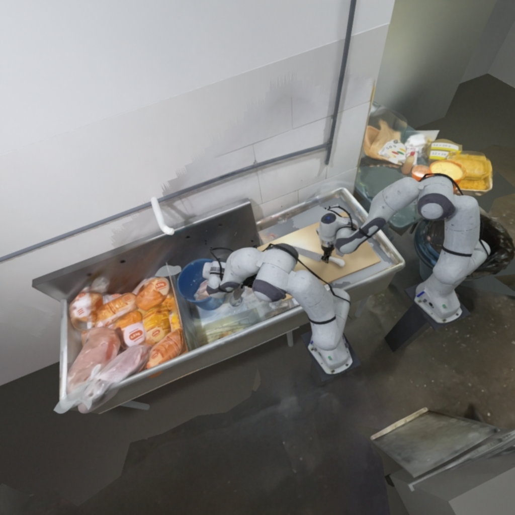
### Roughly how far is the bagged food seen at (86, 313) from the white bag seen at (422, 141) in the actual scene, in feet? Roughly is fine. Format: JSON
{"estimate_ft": 8}

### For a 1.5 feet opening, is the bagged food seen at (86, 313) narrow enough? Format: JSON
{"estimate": true}

